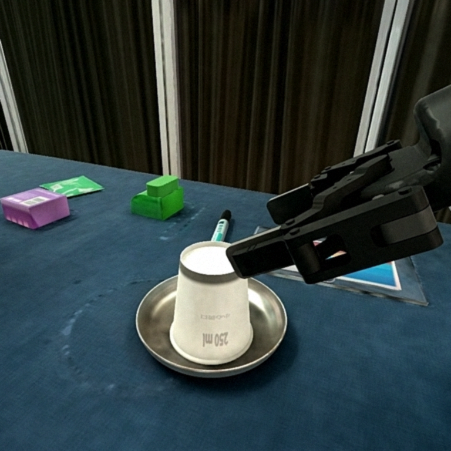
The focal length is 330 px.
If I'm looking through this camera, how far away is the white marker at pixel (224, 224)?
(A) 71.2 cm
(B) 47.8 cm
(B) 47.8 cm
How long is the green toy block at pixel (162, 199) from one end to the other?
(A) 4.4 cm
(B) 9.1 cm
(B) 9.1 cm
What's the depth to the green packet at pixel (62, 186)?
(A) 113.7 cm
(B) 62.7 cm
(B) 62.7 cm
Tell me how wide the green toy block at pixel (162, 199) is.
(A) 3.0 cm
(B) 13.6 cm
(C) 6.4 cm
(C) 6.4 cm
